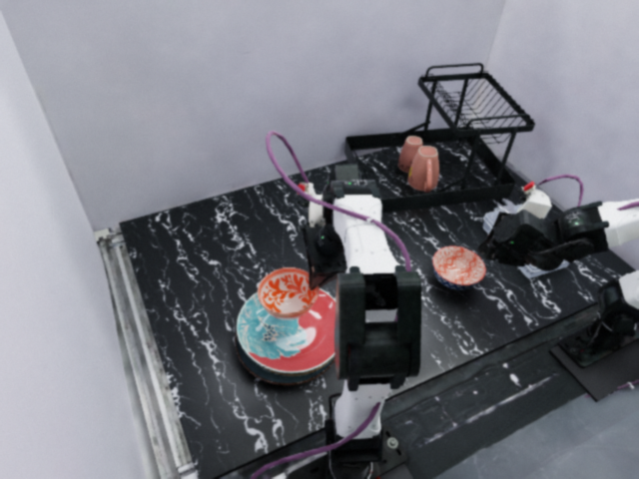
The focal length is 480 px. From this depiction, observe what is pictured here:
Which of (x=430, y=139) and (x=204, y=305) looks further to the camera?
(x=430, y=139)

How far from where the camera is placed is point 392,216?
1284 millimetres

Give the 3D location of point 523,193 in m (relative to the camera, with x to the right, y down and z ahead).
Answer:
(0.400, -0.091, 0.948)

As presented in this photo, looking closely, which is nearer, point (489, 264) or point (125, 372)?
point (125, 372)

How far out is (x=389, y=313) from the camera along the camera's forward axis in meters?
1.06

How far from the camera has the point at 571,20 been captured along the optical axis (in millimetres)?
1133

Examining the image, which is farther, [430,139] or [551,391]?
[430,139]

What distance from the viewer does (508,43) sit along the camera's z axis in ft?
4.46

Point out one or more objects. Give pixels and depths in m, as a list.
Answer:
- black dish rack (387, 207): 1.242 m
- orange bowl (278, 297): 0.935 m
- patterned bowl (452, 262): 1.144 m

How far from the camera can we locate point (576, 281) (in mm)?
1147

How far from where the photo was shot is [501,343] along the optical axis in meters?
1.02

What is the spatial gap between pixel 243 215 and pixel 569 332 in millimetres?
815

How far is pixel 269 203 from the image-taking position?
4.262 feet

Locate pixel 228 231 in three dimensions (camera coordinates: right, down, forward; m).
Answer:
(-0.230, -0.021, 1.218)

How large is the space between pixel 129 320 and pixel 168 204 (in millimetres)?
338

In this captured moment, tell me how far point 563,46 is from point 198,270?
1030mm

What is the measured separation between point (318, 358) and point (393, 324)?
15.94 inches

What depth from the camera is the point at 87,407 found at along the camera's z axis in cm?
56.8
